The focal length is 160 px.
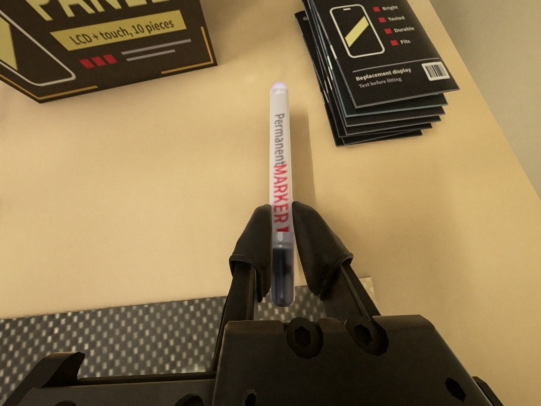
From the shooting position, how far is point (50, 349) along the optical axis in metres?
0.107

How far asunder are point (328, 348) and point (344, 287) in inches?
1.22

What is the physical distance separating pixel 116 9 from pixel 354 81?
0.597 ft

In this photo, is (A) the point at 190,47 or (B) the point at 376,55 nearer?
(B) the point at 376,55

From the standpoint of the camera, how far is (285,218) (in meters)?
0.095

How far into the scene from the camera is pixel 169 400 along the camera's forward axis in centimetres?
2.6

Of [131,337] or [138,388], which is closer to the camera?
[138,388]

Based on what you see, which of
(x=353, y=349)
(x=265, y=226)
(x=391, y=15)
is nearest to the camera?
(x=353, y=349)

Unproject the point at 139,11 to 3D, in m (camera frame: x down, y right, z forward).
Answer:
(-0.144, -0.099, 0.118)

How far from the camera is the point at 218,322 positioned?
0.113 meters

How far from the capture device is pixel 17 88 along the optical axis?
0.136m

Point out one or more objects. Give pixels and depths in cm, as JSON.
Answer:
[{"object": "black packet", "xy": [362, 51], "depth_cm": 12.3}, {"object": "white marker", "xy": [277, 139], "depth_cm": 10.9}]

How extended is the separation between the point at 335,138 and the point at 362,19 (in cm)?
9.5

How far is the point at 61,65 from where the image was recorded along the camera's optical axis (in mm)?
132

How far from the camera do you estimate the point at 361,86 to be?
0.117 meters

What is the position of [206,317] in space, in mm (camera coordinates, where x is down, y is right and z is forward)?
(83, -47, 114)

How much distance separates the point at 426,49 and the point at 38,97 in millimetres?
343

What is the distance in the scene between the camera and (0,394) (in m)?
0.101
